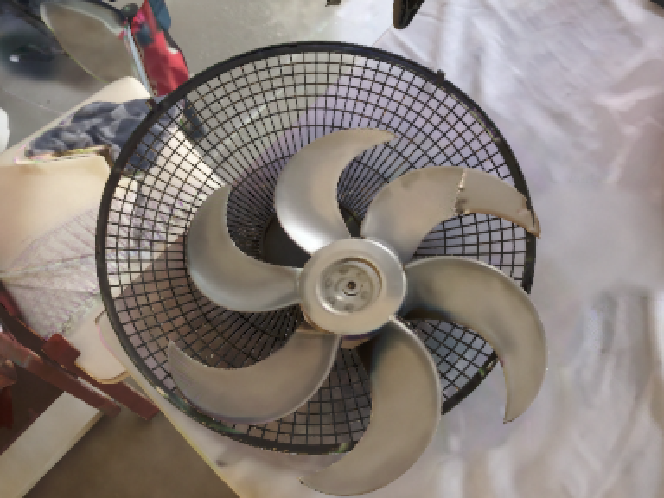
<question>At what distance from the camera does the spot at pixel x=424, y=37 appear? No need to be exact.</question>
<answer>91cm</answer>
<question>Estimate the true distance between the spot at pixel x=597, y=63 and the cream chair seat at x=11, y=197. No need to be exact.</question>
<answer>94cm</answer>
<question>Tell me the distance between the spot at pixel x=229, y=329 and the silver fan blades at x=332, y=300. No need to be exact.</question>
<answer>13cm</answer>
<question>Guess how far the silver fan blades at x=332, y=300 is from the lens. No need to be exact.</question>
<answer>72cm</answer>
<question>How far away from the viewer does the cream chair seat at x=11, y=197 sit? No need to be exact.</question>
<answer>125cm</answer>
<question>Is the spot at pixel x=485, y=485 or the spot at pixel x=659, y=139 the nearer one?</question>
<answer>the spot at pixel x=485, y=485</answer>
